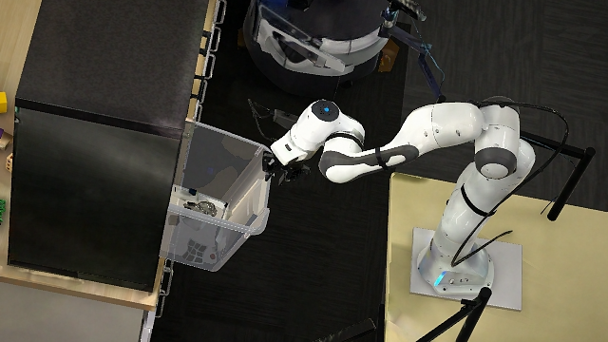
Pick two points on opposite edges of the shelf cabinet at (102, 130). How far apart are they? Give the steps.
Real size ≈ 40.1 cm
Edges: (14, 114), (180, 146)
Size in the image = √((180 - 14)² + (146 - 114)²) = 169 px
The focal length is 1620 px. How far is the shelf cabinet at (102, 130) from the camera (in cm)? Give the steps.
Distance from the camera = focal length × real size / size in the image = 1620 × 40.1 / 169 = 384.4 cm
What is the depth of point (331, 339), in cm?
398.4
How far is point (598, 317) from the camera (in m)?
4.624
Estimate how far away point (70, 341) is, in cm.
470.2
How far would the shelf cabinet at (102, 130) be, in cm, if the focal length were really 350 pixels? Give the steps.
Distance from the camera = focal length × real size / size in the image = 350 × 40.1 / 169 = 83.0 cm
